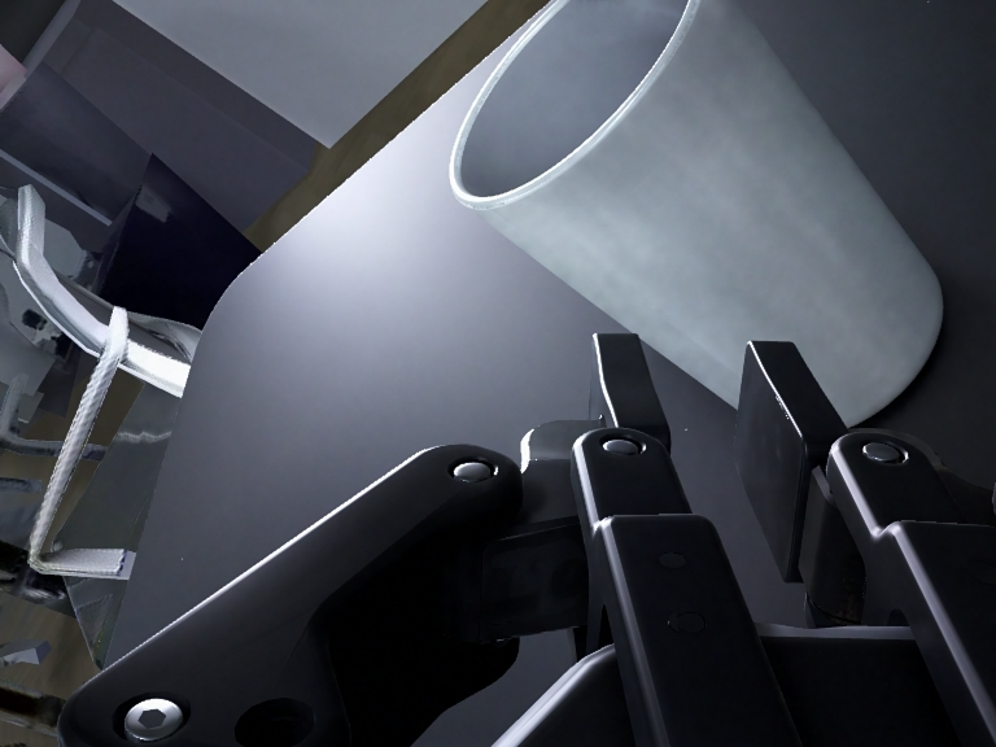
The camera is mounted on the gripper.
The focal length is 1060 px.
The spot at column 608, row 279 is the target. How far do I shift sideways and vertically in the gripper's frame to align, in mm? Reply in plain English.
The sideways and vertical offset from the gripper's axis to the spot at column 608, row 279 is 4 mm to the left and 13 mm down.
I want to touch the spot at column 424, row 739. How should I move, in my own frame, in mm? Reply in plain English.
To bring the fingertips to the spot at column 424, row 739, the gripper must move 59 mm to the left, 211 mm down and 146 mm forward.
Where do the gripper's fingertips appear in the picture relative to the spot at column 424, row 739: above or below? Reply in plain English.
In the picture, the gripper's fingertips are above the spot at column 424, row 739.
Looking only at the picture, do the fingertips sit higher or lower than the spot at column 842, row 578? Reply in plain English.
In the picture, the fingertips appear higher than the spot at column 842, row 578.
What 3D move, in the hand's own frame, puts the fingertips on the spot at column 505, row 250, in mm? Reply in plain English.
The hand-frame displacement from the fingertips to the spot at column 505, row 250 is 29 mm to the left, 84 mm down and 340 mm forward.
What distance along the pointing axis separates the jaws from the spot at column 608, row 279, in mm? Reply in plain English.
The remaining forward travel before the fingers are even with the spot at column 608, row 279 is 94 mm.
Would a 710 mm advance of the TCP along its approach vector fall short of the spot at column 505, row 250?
no
